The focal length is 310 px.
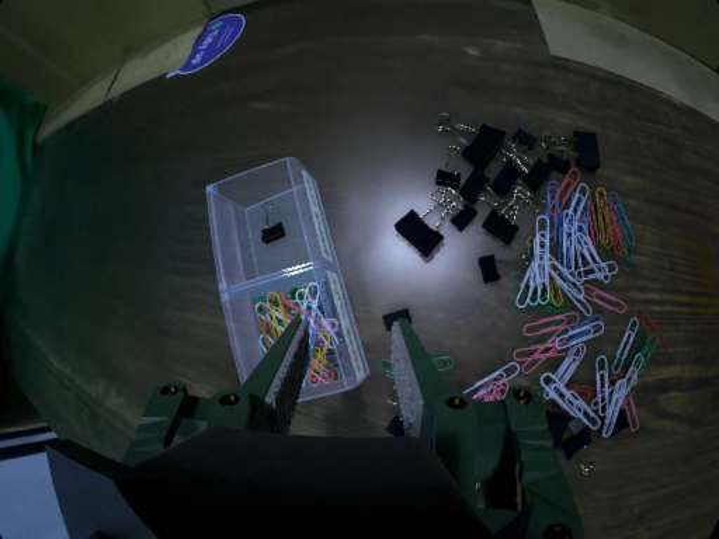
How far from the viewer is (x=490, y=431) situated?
0.069 metres

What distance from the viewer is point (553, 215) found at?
0.658ft

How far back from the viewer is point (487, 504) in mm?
64

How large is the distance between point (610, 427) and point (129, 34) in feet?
2.901

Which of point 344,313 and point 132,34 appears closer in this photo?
point 344,313

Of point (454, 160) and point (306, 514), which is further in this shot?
point (454, 160)

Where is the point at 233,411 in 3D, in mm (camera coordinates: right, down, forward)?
(-32, 36, 68)

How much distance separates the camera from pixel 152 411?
0.202ft

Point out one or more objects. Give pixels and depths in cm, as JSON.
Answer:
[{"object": "binder clip", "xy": [475, 188], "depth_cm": 21.5}]

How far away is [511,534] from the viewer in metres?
0.010

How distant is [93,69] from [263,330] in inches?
30.70

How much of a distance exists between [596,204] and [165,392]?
0.292 m

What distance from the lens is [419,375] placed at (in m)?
0.096

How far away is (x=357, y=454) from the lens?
0.069ft

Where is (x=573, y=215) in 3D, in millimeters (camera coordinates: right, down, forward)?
(162, -41, 192)

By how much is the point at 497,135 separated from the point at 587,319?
0.159 meters

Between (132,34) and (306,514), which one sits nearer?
(306,514)

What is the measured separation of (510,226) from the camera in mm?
205
